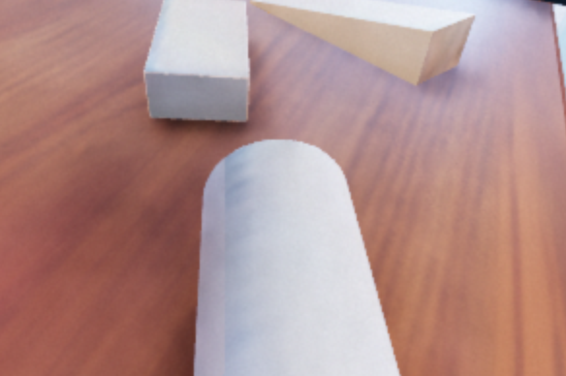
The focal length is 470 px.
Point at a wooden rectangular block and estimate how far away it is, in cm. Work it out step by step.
Pixel: (212, 53)
Edges: (149, 55), (247, 60)
Span in the image = √((247 − 149)² + (60 − 55)²) = 98 px
Physical span ≈ 2.8 cm
Distance from the camera = focal length × physical span ÷ span in the image = 470 × 2.8 ÷ 98 = 13.4 cm
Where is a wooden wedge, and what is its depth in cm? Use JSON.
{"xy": [398, 43], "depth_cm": 17.0}
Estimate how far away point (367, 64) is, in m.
0.18
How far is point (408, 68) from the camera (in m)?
0.17
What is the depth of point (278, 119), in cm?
14.8
